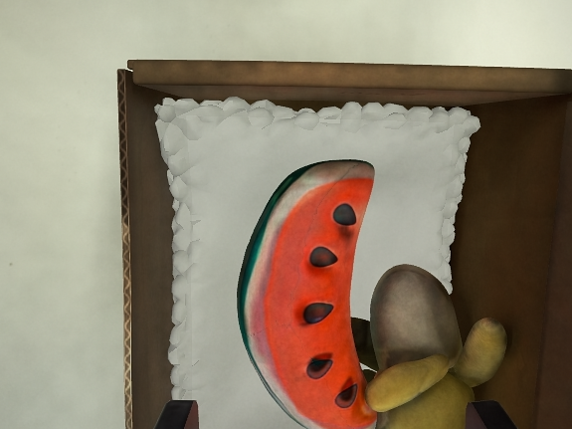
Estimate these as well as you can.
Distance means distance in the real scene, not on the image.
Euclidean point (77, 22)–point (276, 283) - 19 cm
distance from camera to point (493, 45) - 27 cm
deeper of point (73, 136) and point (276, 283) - point (73, 136)
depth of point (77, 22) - 27 cm
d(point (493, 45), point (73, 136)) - 25 cm
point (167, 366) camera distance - 23 cm
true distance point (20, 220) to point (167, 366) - 13 cm
